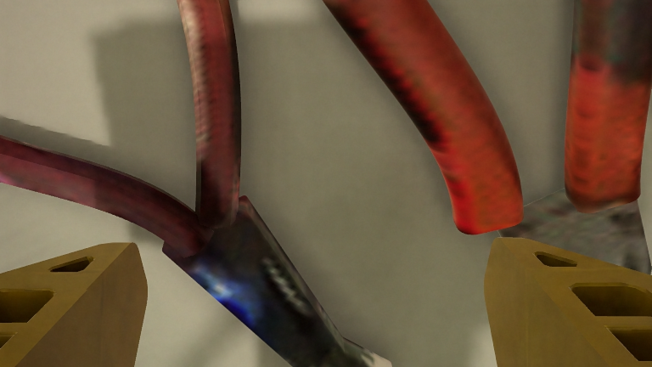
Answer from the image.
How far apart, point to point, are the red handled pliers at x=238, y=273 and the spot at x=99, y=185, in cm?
4.6 cm.
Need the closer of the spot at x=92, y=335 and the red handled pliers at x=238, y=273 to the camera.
The spot at x=92, y=335.
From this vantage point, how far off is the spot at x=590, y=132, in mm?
158 mm.
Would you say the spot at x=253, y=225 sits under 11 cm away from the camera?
Nope.
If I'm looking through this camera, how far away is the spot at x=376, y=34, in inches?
5.5 in.
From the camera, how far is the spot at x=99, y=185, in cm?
15.3 cm.
